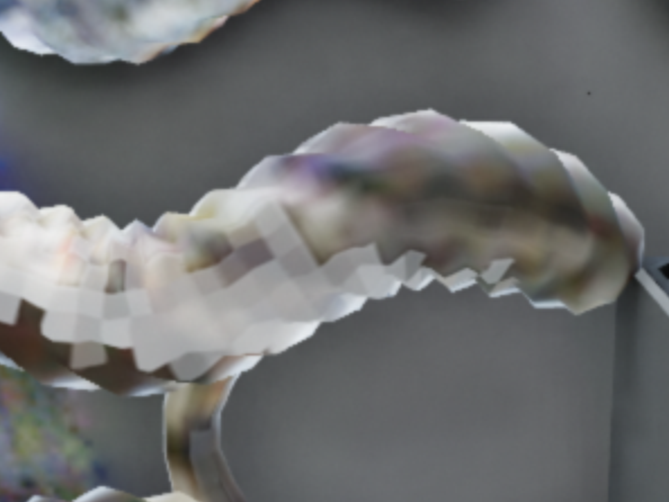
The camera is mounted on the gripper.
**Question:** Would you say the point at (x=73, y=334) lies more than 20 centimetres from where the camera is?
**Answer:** No.

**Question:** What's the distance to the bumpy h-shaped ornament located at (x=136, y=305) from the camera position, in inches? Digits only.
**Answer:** 4.4

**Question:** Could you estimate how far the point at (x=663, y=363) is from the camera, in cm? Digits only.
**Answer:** 10.9

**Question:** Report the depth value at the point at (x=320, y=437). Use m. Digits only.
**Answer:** 0.153

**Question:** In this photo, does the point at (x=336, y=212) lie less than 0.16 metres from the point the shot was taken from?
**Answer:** Yes.

